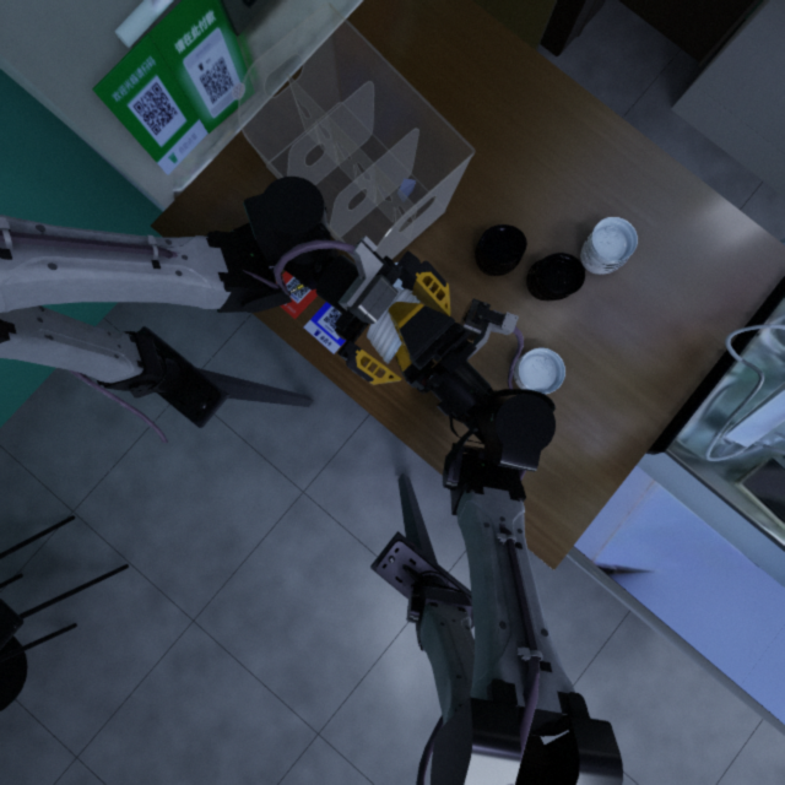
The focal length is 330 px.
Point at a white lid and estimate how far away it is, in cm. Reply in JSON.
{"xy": [550, 377], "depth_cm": 60.9}
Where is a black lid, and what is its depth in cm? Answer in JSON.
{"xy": [501, 243], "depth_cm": 62.3}
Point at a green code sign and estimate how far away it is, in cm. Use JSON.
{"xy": [202, 75], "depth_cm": 53.3}
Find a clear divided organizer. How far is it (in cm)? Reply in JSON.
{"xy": [363, 180], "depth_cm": 56.9}
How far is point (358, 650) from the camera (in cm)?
161.7
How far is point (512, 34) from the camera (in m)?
0.698
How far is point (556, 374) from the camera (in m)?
0.611
